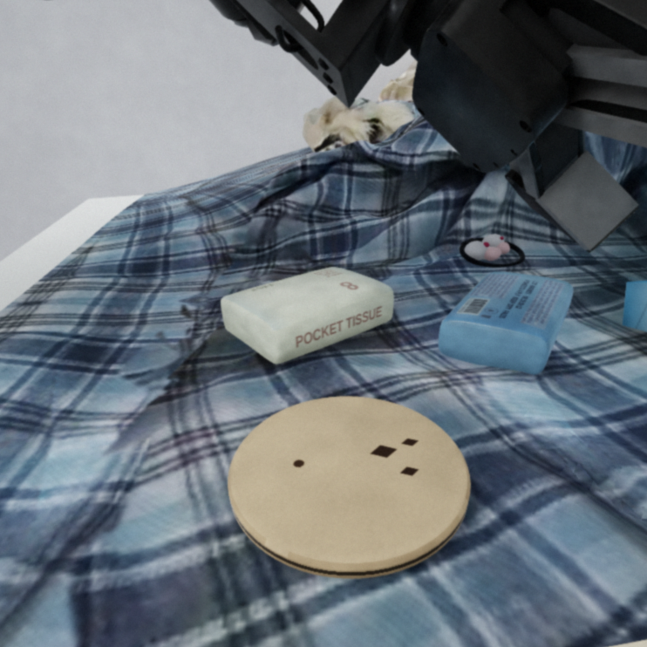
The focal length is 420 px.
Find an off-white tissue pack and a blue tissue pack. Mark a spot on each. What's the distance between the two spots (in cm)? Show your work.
Off-white tissue pack: at (288, 309), depth ~ 18.9 cm
Blue tissue pack: at (509, 337), depth ~ 17.0 cm
Gap in the image plane ~ 9.1 cm
Depth gap = 18.9 - 17.0 = 1.9 cm
Total distance = sqrt(gap in the image plane**2 + depth gap**2) = sqrt(9.1**2 + 1.9**2) = 9.3 cm
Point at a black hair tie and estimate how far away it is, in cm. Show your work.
Pixel: (480, 248)
Opposite edges: (459, 250), (522, 250)
Apparent size = 522 - 459 = 63 px
Actual size ~ 4.5 cm
Distance = focal length * actual size / apparent size = 420 * 4.5 / 63 = 30.0 cm
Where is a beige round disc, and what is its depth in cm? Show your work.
Pixel: (342, 508)
Opposite edges: (227, 487), (470, 487)
Apparent size = 470 - 227 = 243 px
Actual size ~ 6.7 cm
Distance = focal length * actual size / apparent size = 420 * 6.7 / 243 = 11.6 cm
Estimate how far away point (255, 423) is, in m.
0.153
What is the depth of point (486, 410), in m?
0.152
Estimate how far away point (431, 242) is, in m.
0.324
